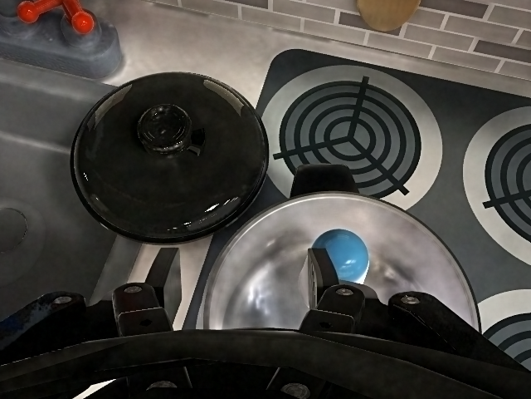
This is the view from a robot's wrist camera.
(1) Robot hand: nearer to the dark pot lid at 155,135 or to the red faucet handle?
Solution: The dark pot lid — that one's closer.
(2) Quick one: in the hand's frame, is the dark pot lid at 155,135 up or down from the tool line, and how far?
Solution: The up/down offset of the dark pot lid at 155,135 from the tool axis, in the tool frame, is 3.4 centimeters up.
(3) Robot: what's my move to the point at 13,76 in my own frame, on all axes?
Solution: Shift 16.2 centimeters to the left, 6.3 centimeters up and 18.5 centimeters forward.
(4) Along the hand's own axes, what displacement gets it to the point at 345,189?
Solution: In the end effector's own frame, reaching the point at 345,189 takes a move of 4.8 centimeters to the right, 1.3 centimeters up and 7.2 centimeters forward.
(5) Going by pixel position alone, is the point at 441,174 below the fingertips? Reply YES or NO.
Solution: NO.
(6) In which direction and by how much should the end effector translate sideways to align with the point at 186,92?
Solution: About 4.2 centimeters to the left.
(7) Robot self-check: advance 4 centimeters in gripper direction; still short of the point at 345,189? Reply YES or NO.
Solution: YES
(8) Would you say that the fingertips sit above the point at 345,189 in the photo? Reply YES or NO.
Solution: NO.
